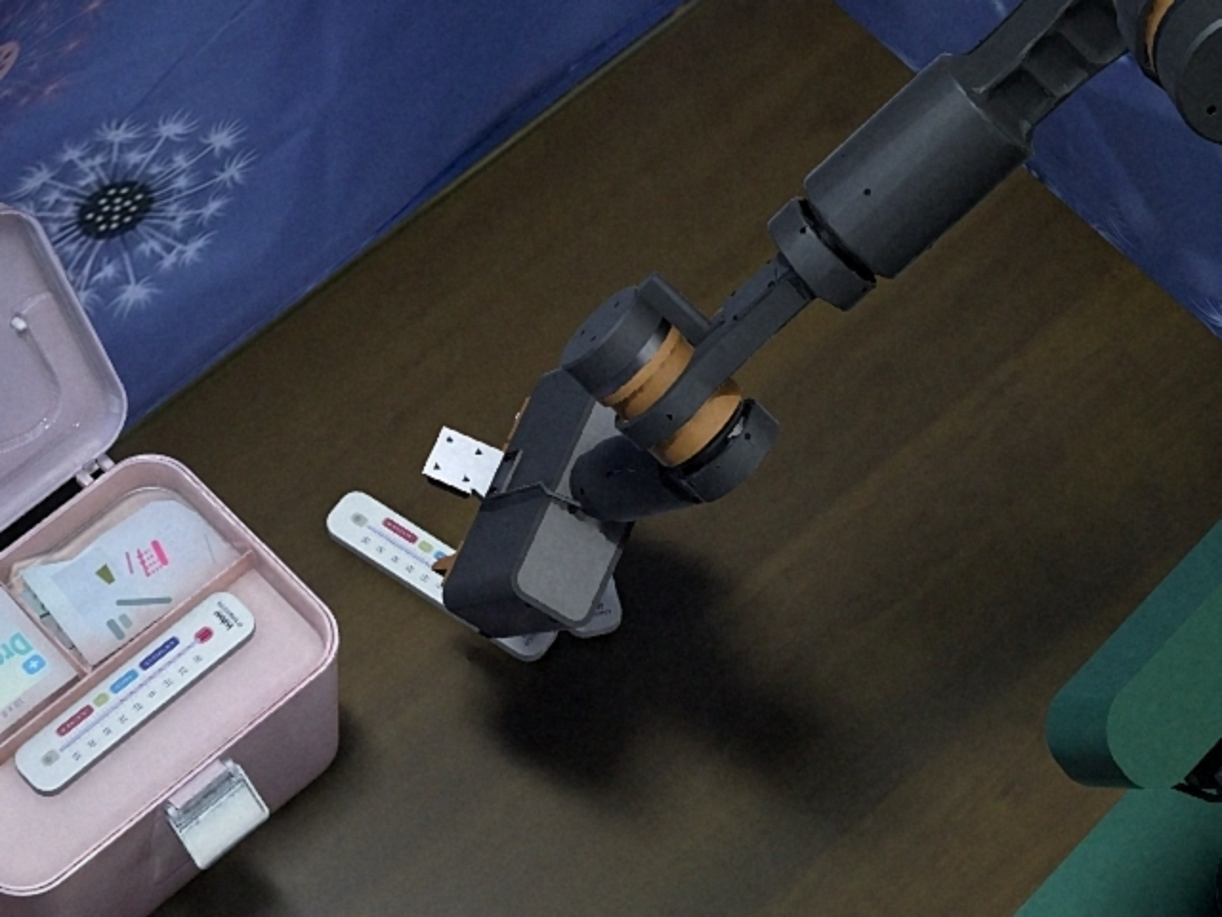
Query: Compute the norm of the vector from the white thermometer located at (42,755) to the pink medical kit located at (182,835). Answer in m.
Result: 0.08
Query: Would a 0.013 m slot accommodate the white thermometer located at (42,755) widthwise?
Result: Nope.
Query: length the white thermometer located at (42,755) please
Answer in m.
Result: 0.14
